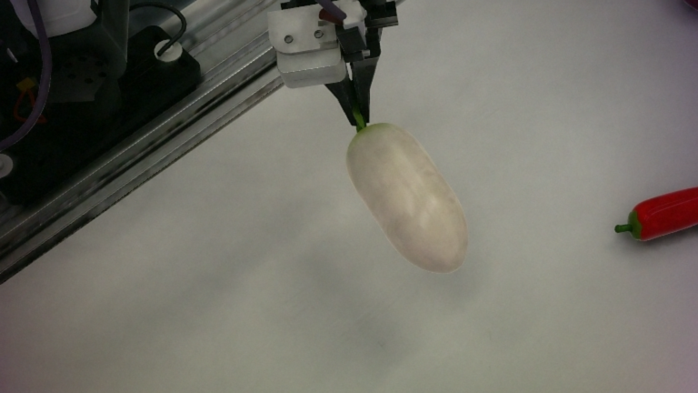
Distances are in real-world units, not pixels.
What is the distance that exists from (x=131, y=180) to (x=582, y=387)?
414mm

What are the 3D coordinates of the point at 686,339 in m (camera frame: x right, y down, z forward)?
(0.260, 0.110, 1.051)

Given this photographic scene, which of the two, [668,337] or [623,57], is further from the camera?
[623,57]

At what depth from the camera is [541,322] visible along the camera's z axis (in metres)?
1.061

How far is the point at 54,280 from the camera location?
1089 mm

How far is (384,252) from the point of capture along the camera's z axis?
43.21 inches

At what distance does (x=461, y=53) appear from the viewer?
3.953 feet

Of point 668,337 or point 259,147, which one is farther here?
point 259,147

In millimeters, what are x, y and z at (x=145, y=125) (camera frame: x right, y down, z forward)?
(-174, -61, 1169)

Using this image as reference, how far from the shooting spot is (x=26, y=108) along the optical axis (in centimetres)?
115.3

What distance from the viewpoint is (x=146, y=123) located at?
1172 millimetres

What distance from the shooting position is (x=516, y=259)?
1.092 meters

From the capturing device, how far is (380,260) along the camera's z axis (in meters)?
1.094

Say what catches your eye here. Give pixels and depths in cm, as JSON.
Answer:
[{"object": "white radish", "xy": [394, 177], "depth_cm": 97.0}, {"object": "red chili pepper", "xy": [685, 201], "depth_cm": 107.8}]

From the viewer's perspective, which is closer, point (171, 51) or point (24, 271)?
point (24, 271)

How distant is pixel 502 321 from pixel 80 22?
39.3 cm

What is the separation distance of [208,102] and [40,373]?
0.963ft

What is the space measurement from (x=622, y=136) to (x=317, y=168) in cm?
25.8
